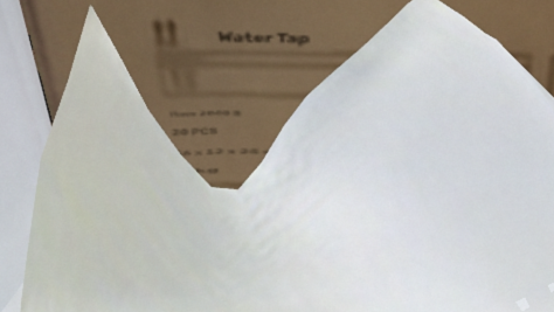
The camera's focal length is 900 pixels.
Depth reading at the spot at pixel (200, 75)?
Options: 157.2 centimeters | 80.9 centimeters | 41.6 centimeters | 21.4 centimeters
Answer: 41.6 centimeters
Work out how far the spot at pixel (403, 252) is from the camera's viewpoint.
Options: 16.7 centimeters | 27.8 centimeters | 10.0 centimeters
Answer: 10.0 centimeters
how far is the spot at pixel (454, 209) from the spot at pixel (403, 252) in real life
Answer: 0.8 centimeters
In three-dimensional space, how far apart are the spot at pixel (547, 171) and the spot at pixel (458, 181)?
Answer: 1.2 centimeters
Which has the larger distance to the camera, the spot at pixel (70, 47) or the spot at pixel (547, 171)?
Options: the spot at pixel (70, 47) | the spot at pixel (547, 171)
Answer: the spot at pixel (70, 47)
the spot at pixel (71, 7) further from lens than the spot at pixel (458, 181)
Options: No | Yes
Answer: Yes
What's the distance to the spot at pixel (454, 209) from the camera position?
Options: 5.9 centimeters | 10.3 centimeters
Answer: 10.3 centimeters
